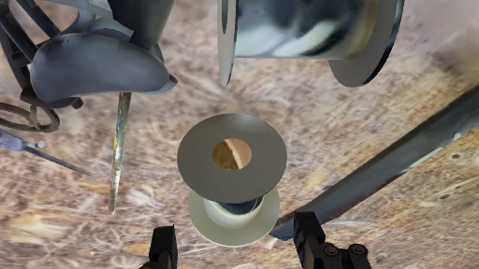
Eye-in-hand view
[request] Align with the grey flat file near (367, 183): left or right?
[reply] right
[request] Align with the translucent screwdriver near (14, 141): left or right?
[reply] left
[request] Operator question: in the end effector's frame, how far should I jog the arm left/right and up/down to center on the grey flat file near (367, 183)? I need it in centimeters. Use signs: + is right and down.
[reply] [9.6, 2.9]
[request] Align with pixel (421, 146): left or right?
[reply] right
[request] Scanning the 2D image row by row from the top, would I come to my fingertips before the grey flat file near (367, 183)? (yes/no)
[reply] no
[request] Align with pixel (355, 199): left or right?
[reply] right
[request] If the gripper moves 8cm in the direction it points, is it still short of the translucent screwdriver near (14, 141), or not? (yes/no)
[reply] no
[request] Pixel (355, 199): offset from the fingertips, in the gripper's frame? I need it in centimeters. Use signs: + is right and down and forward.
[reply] [9.4, 4.9, 8.4]
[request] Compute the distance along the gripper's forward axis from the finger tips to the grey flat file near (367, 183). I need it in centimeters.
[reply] 7.5
